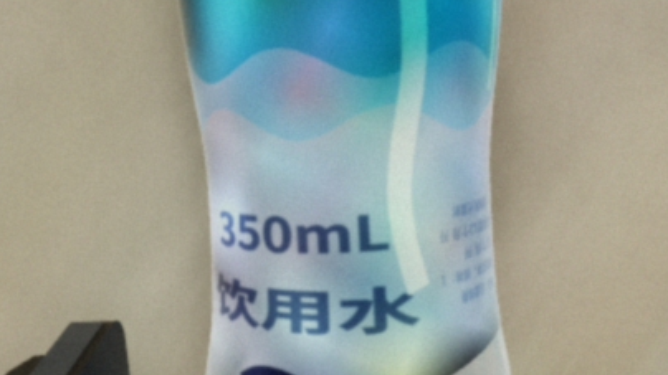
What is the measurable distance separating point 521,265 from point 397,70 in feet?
0.258

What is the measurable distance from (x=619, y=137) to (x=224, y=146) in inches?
3.71

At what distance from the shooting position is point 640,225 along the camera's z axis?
20.9 centimetres

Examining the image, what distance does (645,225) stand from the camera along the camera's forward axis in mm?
209

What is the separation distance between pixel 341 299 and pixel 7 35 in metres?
0.088

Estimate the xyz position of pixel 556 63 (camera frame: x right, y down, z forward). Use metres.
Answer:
(0.047, -0.026, 0.202)

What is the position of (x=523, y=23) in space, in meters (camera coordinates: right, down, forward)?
(0.040, -0.034, 0.200)

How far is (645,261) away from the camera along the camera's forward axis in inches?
8.27

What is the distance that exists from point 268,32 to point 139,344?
84mm

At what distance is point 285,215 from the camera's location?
0.149 m

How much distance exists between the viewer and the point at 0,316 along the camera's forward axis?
0.195m

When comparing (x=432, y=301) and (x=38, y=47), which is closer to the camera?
(x=432, y=301)

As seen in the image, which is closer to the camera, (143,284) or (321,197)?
(321,197)

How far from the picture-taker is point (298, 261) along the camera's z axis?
0.149 m

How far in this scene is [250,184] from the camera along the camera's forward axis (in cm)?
15.2

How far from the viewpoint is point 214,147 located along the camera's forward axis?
15.8 cm

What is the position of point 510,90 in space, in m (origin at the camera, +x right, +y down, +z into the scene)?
(0.037, -0.020, 0.201)

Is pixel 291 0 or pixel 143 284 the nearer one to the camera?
pixel 291 0

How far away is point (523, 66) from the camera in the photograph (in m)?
0.201

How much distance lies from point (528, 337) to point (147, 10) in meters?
0.105

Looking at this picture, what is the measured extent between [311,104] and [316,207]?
16mm
